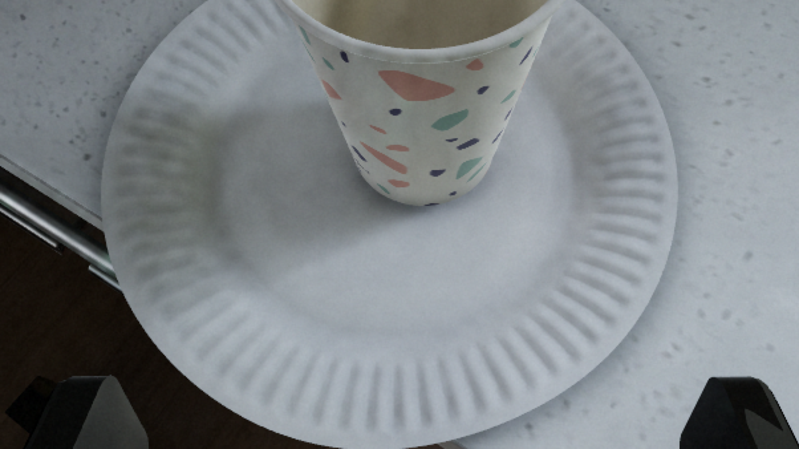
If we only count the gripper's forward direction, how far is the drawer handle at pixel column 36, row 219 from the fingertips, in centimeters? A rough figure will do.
approx. 19 cm

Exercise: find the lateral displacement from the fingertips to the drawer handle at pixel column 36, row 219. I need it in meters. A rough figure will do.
0.21 m to the left

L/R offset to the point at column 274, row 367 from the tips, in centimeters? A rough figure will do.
5 cm to the left

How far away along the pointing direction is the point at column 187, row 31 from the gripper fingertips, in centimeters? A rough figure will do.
approx. 20 cm

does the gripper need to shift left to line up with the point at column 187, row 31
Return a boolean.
true

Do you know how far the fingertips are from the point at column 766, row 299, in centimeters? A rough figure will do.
approx. 19 cm

